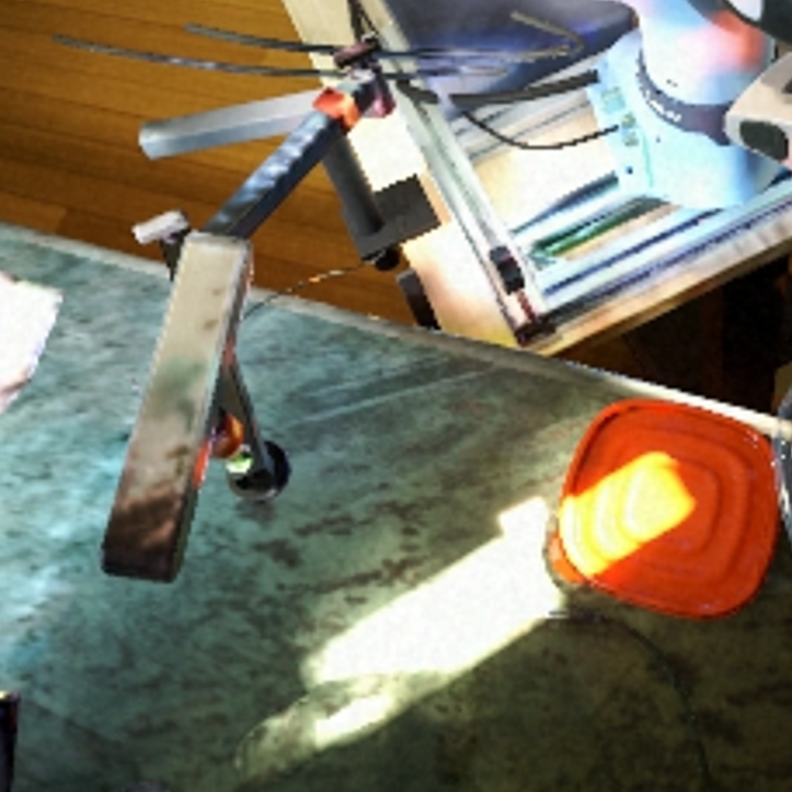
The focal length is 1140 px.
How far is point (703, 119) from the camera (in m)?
0.972
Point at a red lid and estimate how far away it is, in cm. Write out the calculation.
Pixel: (706, 505)
Endpoints: (566, 480), (777, 533)
Span in the image = √((777 − 566)² + (533 − 480)²) = 218 px
True span ≈ 15.9 cm
Distance = focal length × true span / span in the image = 1140 × 15.9 / 218 = 83.1 cm
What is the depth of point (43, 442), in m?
0.990
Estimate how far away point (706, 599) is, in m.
0.818
